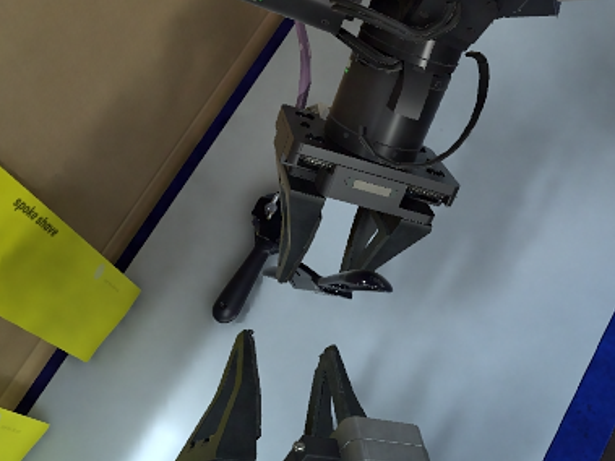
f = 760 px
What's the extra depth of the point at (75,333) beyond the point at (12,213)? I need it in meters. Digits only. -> 0.124
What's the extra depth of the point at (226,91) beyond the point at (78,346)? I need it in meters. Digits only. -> 0.100
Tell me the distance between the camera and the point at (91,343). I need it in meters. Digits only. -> 0.628
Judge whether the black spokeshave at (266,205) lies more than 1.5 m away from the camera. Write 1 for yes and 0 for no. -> 0
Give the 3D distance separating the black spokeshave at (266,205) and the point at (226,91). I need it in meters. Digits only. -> 0.129
